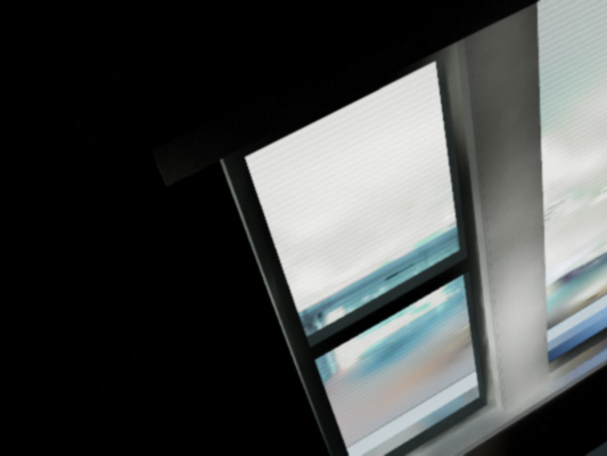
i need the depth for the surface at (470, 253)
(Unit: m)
2.18 meters
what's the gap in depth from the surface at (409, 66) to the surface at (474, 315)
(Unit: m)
0.61 meters
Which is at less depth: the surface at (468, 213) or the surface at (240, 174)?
the surface at (240, 174)
